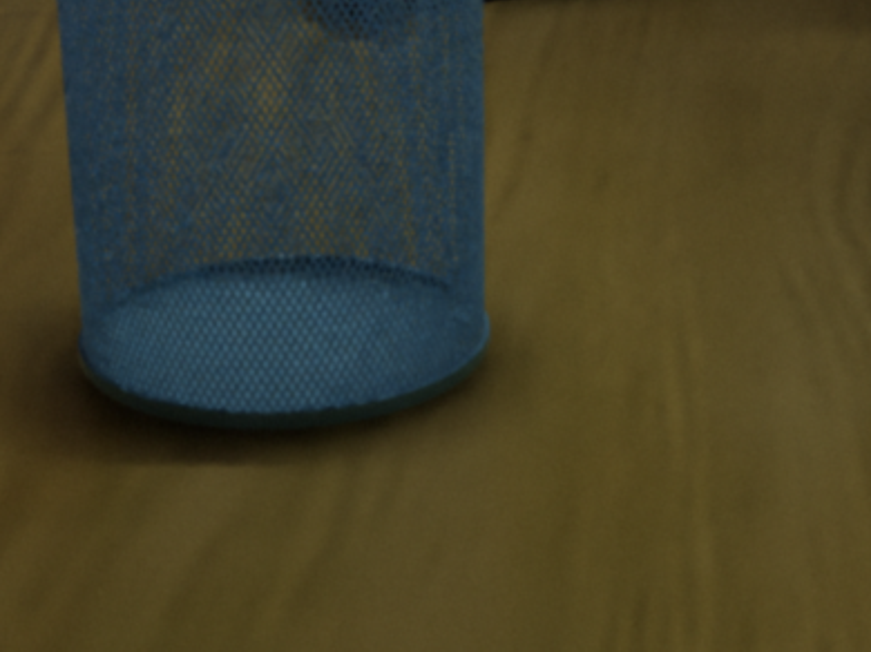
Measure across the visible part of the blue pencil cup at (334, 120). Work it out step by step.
Physical size ≈ 8.2 cm
Endpoints: (67, 120), (484, 120)
Size in the image = 484 - 67 = 417 px
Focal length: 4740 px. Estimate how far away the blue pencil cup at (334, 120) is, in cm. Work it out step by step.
Distance from the camera = focal length × physical size / size in the image = 4740 × 8.2 / 417 = 93.2 cm
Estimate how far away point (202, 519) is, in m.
0.893
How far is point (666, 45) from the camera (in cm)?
114.5
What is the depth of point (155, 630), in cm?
84.9
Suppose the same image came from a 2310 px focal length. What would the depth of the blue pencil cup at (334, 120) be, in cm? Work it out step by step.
Distance from the camera = focal length × physical size / size in the image = 2310 × 8.2 / 417 = 45.4 cm
